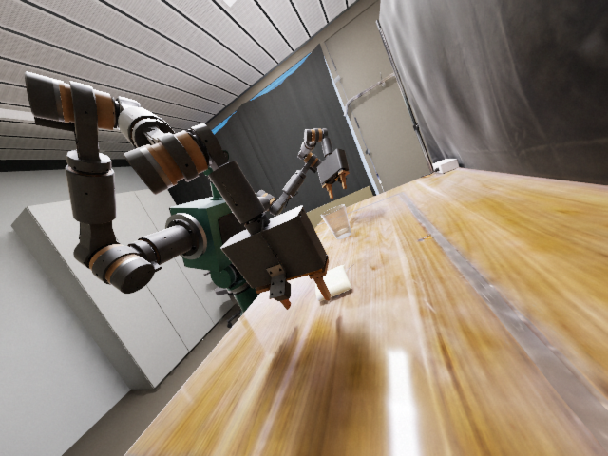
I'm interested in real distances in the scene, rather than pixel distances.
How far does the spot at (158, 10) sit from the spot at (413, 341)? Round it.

That's roughly 203 centimetres.

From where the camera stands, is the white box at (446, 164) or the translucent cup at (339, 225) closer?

The translucent cup is nearer the lens.

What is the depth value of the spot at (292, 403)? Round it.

24 centimetres from the camera.

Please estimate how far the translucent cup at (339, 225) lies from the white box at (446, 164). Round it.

Around 67 centimetres, point to point.

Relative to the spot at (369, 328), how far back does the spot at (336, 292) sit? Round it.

11 centimetres more distance.

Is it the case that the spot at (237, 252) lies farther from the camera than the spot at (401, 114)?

No.

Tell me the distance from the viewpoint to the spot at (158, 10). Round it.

Its depth is about 125 centimetres.

